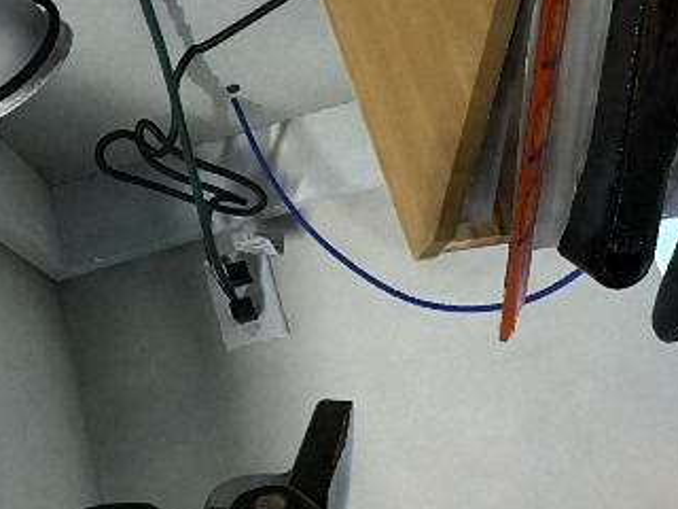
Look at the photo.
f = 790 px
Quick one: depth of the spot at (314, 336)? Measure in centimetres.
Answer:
about 86.9 centimetres
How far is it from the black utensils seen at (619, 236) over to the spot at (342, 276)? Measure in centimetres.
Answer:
about 64.5 centimetres
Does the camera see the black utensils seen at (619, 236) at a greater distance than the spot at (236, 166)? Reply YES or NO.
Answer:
NO
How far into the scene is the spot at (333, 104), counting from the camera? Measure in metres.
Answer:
about 0.934 metres
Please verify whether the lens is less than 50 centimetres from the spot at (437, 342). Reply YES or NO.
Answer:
NO
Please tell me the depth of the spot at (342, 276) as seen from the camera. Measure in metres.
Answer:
about 0.888 metres
